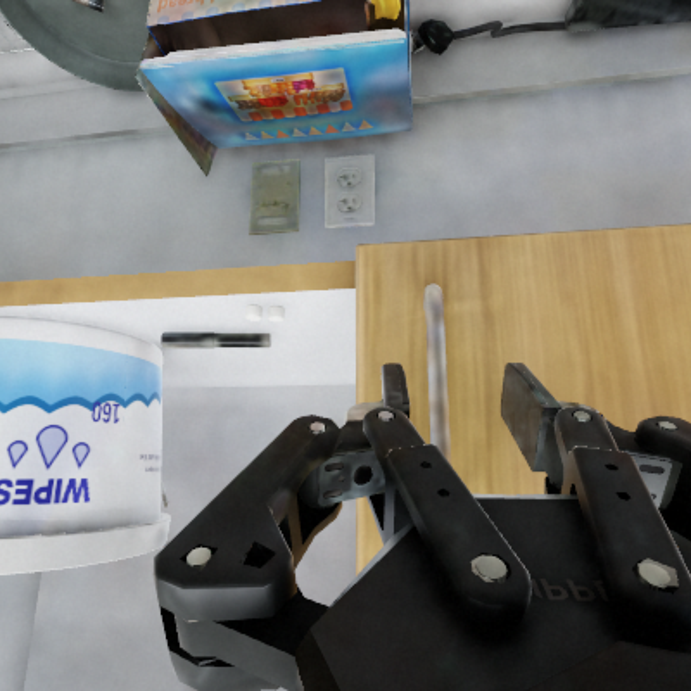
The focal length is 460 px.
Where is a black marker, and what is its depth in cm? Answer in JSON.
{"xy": [187, 337], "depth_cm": 34.4}
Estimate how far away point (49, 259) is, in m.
0.707
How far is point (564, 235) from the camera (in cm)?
23.2
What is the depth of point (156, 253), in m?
0.680
